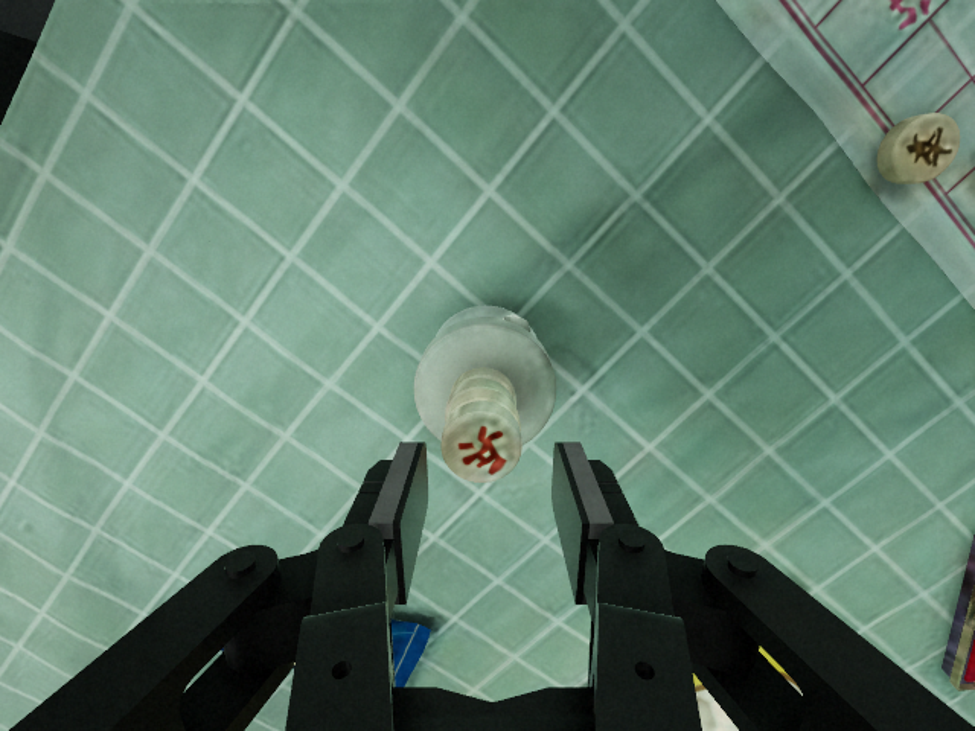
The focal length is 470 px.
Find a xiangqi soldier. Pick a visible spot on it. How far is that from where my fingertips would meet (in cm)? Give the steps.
Where the fingertips would meet: at (490, 482), depth ~ 13.1 cm
Xiangqi soldier: at (474, 445), depth ~ 14.4 cm
Ahead = object depth - fingertip depth = 14.4 - 13.1 = 1.3 cm
Right of the fingertips ~ -0.5 cm
Down from the fingertips ~ -0.8 cm
Straight-line distance = sqrt(ahead**2 + right**2 + down**2) = sqrt(1.3**2 + (-0.5)**2 + (-0.8)**2) = 1.6 cm
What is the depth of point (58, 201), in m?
0.202
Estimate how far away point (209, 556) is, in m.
0.268
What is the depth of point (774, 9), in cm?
17.6
